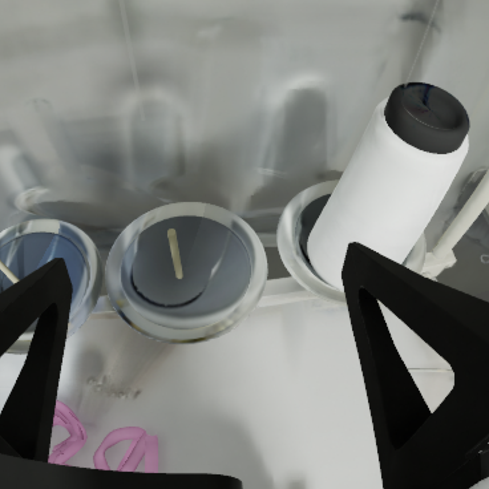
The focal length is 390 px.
> Give me the in-plane correction for aiming the gripper at the large white thread cone seen at (411,173). Roughly is fine.
Right: 4 inches, then up: 0 inches
> Quick sanity check: is the surface at (407,211) closer than 10 inches to the end effector tips?
Yes
> Please report the distance between the fingertips and the surface at (421,154). Roughly is fine.
5 inches
> What forward distance along the tool axis separates the fingertips from the surface at (413,223)? Roughly is fine.
3 inches
> is the surface at (413,223) more right than the gripper fingers
Yes
> Compute the depth of the large white thread cone seen at (411,173) in camera coordinates. Roughly is fine.
7 inches
